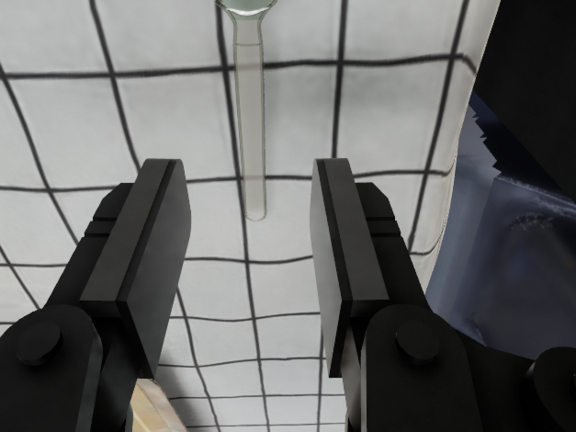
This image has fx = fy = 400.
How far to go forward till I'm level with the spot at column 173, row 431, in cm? In the pointing direction, the distance still to close between the jaws and the spot at column 173, row 431 is 4.6 cm.
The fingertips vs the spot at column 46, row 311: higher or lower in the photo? In the photo, the fingertips appear higher than the spot at column 46, row 311.
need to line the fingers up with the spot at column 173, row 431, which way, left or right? To grasp the spot at column 173, row 431, the jaws have to slide left.
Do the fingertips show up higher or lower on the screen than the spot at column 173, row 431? In the image, the fingertips appear higher than the spot at column 173, row 431.
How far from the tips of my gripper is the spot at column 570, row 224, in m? Right now, the spot at column 570, row 224 is 0.357 m from the gripper tips.
